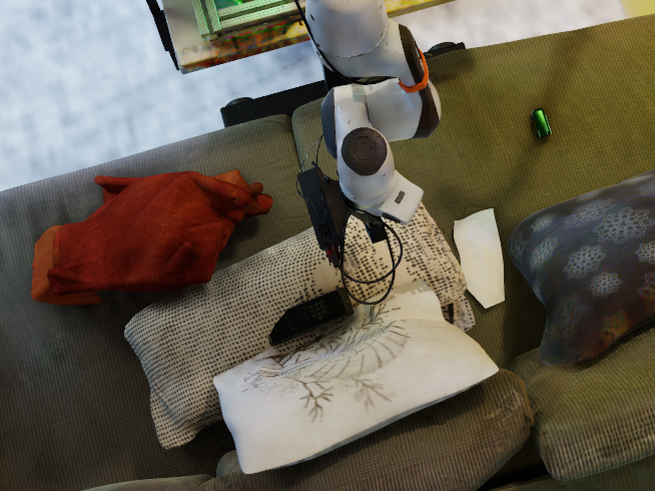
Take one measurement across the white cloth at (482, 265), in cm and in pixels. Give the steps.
Actual size ≈ 18.2 cm
Edge pixels: (471, 214), (491, 306)
Size in the image = √((491 − 471)² + (306 − 214)²) = 94 px
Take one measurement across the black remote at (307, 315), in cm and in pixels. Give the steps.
Actual size ≈ 14.6 cm
Edge pixels: (271, 331), (349, 299)
Size in the image = √((349 − 271)² + (331 − 299)²) = 84 px
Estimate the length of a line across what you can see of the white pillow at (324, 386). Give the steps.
Actual size ≈ 39.9 cm
Edge pixels: (229, 429), (457, 327)
Size in the image = √((457 − 229)² + (429 − 327)²) = 250 px
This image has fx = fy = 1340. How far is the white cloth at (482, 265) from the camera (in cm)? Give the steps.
Depth = focal length × actual size / size in the image = 1340 × 18.2 / 94 = 259.4 cm
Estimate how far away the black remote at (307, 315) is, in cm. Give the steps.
Depth = focal length × actual size / size in the image = 1340 × 14.6 / 84 = 232.9 cm
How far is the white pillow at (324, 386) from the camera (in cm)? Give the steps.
Depth = focal length × actual size / size in the image = 1340 × 39.9 / 250 = 213.9 cm
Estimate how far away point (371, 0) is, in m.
1.753
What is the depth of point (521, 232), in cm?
250.4
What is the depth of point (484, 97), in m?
2.622
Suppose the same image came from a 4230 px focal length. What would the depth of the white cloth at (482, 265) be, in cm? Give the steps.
Depth = focal length × actual size / size in the image = 4230 × 18.2 / 94 = 819.0 cm
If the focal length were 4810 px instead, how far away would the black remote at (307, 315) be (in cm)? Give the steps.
Depth = focal length × actual size / size in the image = 4810 × 14.6 / 84 = 836.0 cm
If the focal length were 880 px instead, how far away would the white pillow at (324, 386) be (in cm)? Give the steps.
Depth = focal length × actual size / size in the image = 880 × 39.9 / 250 = 140.4 cm
